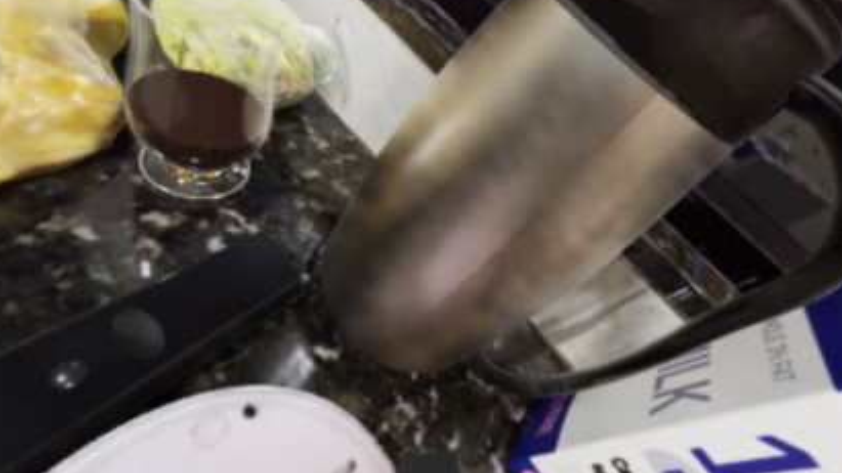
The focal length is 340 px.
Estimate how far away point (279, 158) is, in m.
0.276
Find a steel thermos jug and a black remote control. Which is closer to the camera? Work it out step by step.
Steel thermos jug: pixel (564, 97), depth ≈ 10.8 cm
Black remote control: pixel (41, 379), depth ≈ 12.8 cm
Compare the depths: 10.8 < 12.8
Closer: steel thermos jug
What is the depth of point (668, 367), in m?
0.188
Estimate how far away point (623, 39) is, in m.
0.097
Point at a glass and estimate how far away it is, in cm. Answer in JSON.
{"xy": [179, 21], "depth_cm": 18.7}
